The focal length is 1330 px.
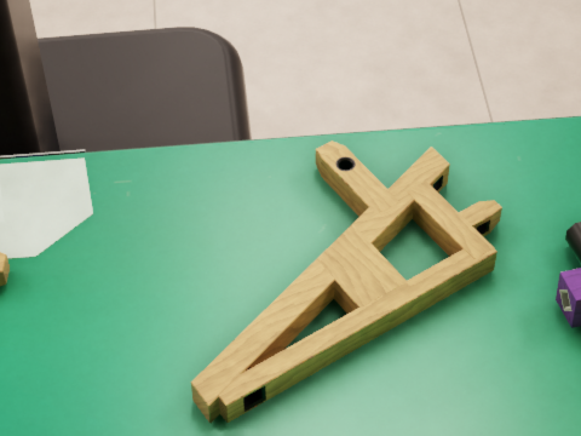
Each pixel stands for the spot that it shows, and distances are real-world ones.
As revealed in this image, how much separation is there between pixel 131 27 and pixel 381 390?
1.452 m

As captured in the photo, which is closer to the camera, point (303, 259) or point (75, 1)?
point (303, 259)

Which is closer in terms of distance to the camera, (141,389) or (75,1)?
(141,389)

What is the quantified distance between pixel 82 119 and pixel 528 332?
0.960 metres

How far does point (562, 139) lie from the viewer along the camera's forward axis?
0.667 metres

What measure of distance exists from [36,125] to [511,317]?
0.761 meters

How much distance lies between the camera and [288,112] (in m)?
1.836

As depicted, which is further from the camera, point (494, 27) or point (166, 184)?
point (494, 27)

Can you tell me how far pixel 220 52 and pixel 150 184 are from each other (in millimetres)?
914

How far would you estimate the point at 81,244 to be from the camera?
62.4 cm

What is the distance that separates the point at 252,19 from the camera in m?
1.960

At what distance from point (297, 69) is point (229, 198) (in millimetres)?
1265

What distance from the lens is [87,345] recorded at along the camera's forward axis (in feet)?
1.924

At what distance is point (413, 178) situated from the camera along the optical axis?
630 millimetres

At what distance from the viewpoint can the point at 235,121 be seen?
1473mm

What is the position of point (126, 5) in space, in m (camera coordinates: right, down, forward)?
(-0.244, -0.317, 1.984)

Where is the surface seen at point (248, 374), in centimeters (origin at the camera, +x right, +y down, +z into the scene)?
(-1.7, 6.6, 55.9)

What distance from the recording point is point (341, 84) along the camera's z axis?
187.1 cm

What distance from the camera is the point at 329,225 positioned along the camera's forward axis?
63.1 centimetres

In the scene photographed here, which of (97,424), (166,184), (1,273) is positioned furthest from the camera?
(166,184)

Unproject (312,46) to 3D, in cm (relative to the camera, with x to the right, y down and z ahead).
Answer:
(3.2, -24.6, 192.2)

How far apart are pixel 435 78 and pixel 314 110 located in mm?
182

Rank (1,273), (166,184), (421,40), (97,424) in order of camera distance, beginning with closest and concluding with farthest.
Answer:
1. (97,424)
2. (1,273)
3. (166,184)
4. (421,40)
